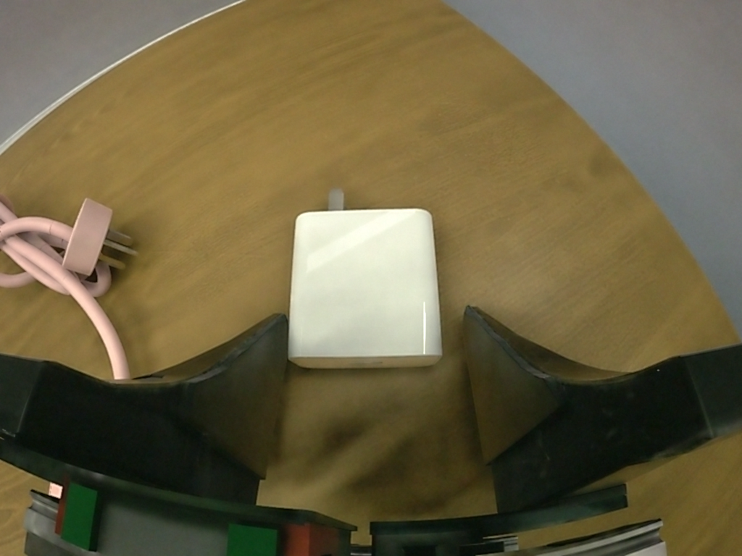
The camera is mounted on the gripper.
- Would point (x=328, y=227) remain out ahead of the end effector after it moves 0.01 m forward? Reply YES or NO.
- YES.
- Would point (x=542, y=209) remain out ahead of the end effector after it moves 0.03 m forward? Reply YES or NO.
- YES.
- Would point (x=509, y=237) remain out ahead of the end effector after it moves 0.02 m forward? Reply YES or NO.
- YES.
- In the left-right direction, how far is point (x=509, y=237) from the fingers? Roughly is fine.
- It's 7 cm right.
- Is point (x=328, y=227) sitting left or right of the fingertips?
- The answer is left.
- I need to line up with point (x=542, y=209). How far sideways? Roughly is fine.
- For point (x=542, y=209): 9 cm right.
